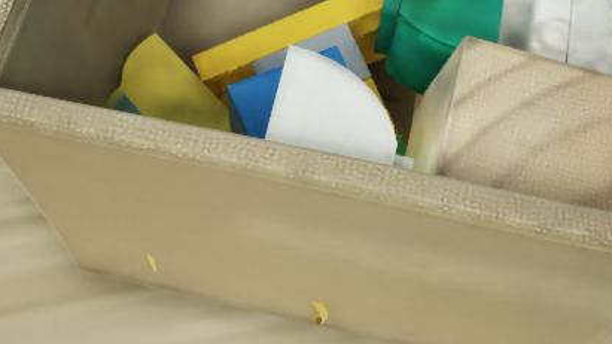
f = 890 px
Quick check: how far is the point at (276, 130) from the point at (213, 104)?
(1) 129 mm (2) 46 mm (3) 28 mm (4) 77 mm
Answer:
4
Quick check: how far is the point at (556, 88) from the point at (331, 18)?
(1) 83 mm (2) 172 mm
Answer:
1
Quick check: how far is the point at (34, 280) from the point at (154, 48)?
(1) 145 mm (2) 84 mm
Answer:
2
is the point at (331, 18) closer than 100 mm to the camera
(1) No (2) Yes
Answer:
1
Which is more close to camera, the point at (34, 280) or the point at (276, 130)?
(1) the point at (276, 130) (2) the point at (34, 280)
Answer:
1
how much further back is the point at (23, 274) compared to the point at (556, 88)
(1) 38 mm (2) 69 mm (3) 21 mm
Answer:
2
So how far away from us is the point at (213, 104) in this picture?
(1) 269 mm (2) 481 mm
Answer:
1
